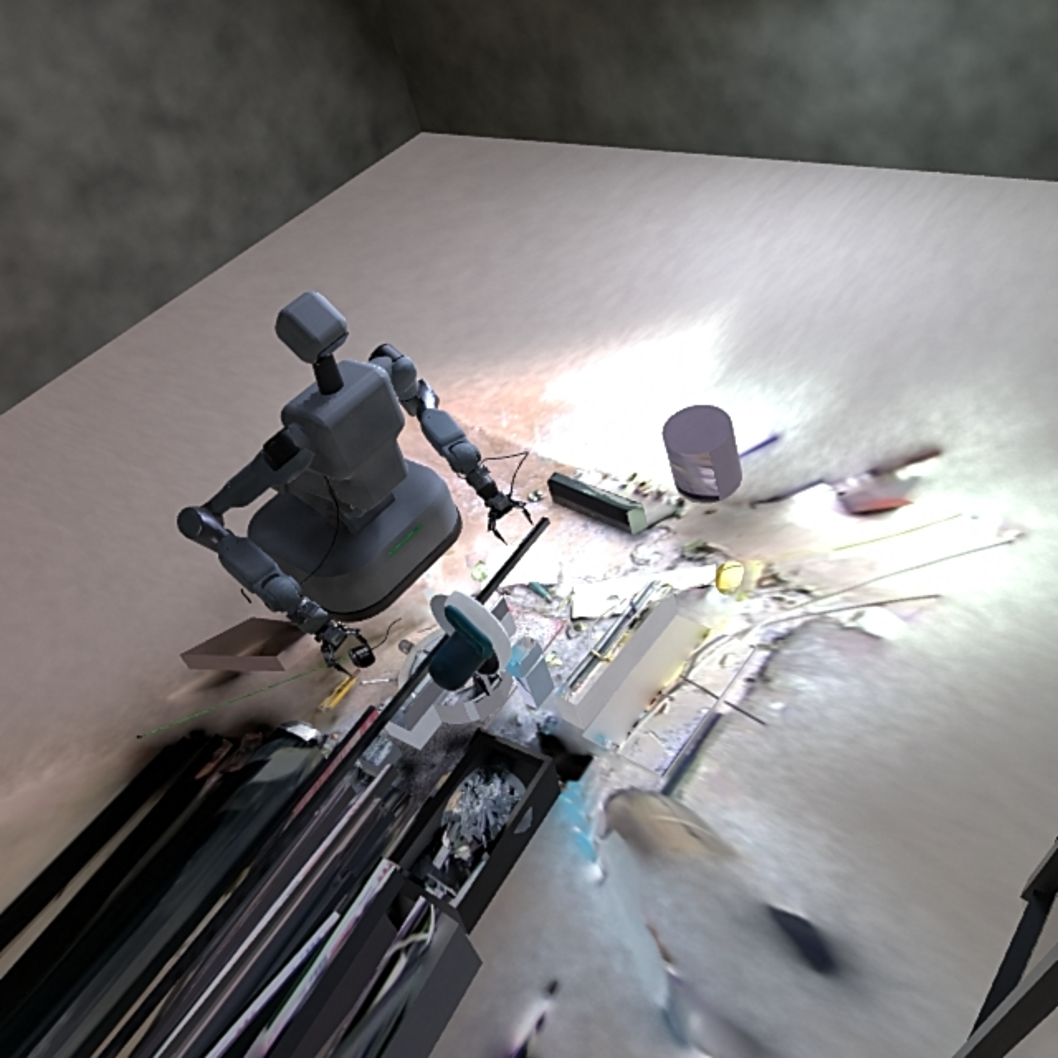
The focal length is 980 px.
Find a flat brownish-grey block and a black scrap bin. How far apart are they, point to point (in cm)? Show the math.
Flat brownish-grey block: pixel (265, 635), depth: about 313.6 cm
Black scrap bin: pixel (501, 789), depth: about 244.7 cm
Difference across the image: about 83.6 cm
Depth difference = 313.6 - 244.7 = 68.9 cm
Total distance = sqrt(difference across the image^2 + depth difference^2) = sqrt(83.6^2 + 68.9^2) = 108.3 cm
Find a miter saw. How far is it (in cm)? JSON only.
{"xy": [476, 657], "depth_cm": 247.2}
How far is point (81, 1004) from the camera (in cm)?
233.0
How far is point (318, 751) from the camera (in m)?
2.76
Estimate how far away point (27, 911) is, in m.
2.65
